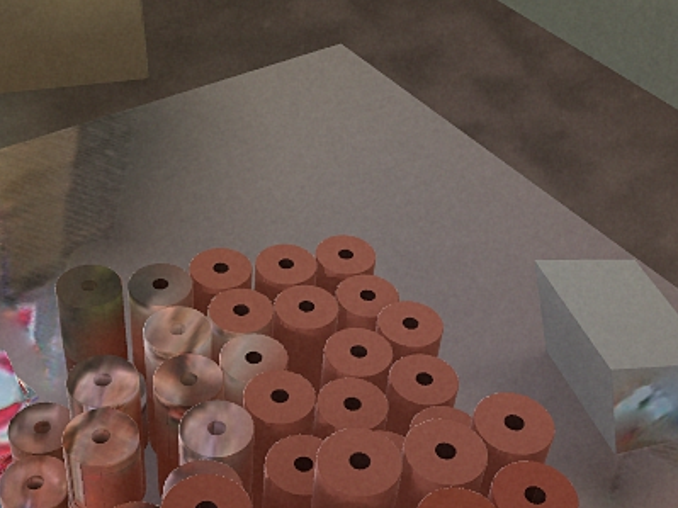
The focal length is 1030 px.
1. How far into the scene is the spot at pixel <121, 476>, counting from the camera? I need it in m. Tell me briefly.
1.07m, roughly.
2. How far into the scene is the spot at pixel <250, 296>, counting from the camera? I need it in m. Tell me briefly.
1.25m, roughly.
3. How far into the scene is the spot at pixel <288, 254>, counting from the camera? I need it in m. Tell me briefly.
1.32m, roughly.
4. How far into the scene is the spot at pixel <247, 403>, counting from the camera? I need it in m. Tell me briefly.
1.10m, roughly.
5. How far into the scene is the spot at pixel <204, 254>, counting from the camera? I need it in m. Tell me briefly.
1.30m, roughly.
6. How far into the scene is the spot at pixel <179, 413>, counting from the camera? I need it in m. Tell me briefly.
1.12m, roughly.
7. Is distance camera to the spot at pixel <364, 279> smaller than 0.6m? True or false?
False
